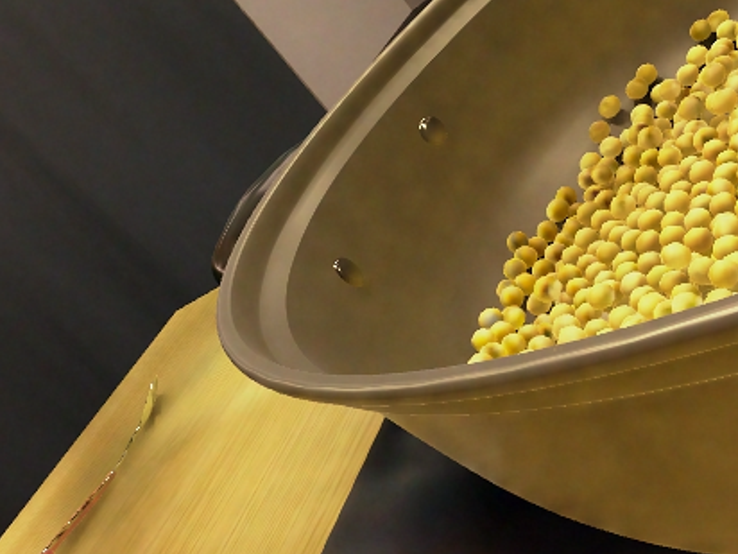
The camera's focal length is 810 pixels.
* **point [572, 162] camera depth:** 278 mm
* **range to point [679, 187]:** 227 mm
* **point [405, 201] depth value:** 253 mm
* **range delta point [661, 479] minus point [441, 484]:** -122 mm
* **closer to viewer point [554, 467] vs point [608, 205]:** Point [554, 467]
